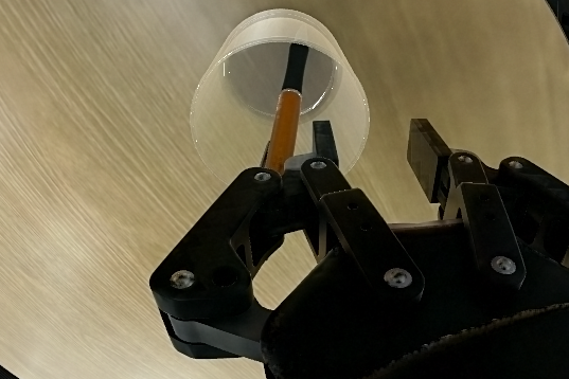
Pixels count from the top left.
The off-center distance of point column 57, row 311 from the gripper centerline is 12.5 inches to the left.
Before approaching point column 53, row 310, the arm must first move 12.7 inches to the left and 11.0 inches down.
In this image, point column 114, row 92 sits on the gripper's left.
